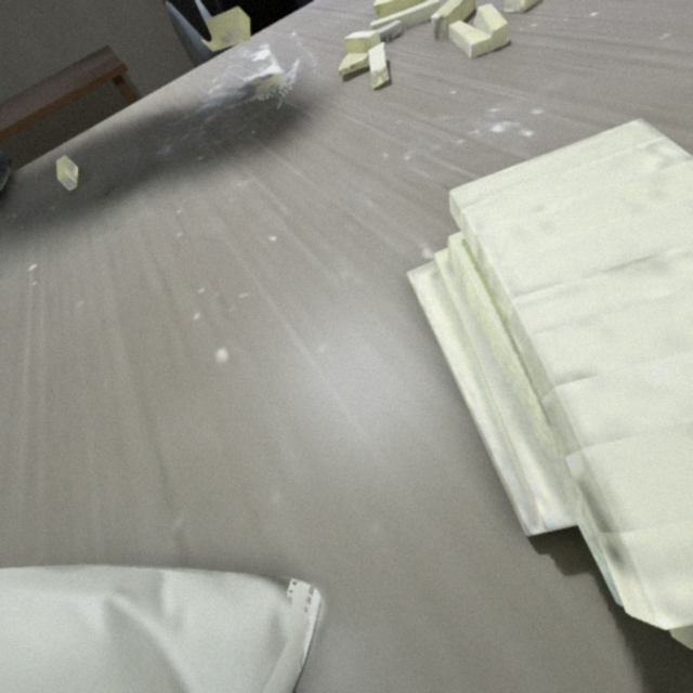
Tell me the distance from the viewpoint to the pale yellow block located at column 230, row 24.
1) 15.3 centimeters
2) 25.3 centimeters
2
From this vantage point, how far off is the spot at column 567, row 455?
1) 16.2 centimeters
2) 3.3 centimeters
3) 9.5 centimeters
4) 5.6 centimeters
4
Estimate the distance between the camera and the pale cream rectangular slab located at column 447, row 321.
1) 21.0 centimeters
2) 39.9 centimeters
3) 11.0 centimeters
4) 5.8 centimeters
3
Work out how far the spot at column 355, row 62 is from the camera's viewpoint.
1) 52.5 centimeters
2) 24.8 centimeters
2
